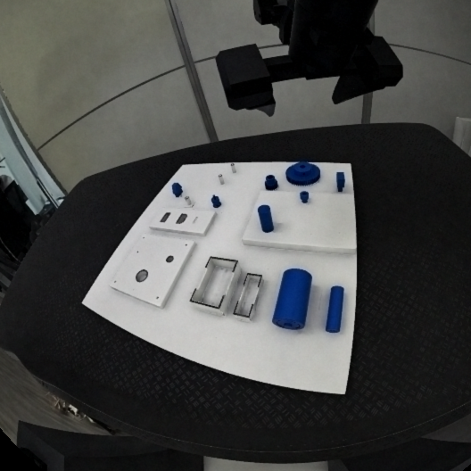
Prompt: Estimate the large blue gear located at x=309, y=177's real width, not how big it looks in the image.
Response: 6.2 centimeters.

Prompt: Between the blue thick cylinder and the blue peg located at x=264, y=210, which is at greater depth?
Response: The blue peg.

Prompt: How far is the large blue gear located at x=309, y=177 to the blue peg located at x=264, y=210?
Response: 14.3 centimeters.

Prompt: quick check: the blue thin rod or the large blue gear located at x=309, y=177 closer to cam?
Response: The blue thin rod.

